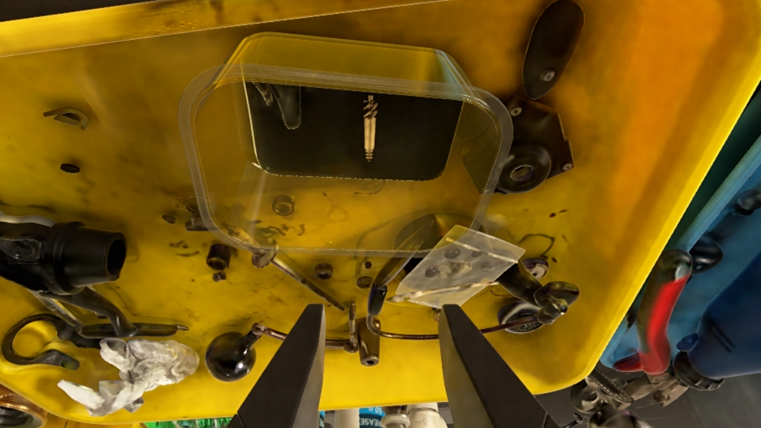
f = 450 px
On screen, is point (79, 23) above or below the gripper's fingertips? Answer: above
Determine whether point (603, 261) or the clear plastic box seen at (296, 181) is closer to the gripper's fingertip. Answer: the clear plastic box
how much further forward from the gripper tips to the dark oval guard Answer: 0.094 m
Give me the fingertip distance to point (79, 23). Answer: 0.111 m
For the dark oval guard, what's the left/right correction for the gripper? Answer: 0.064 m to the right
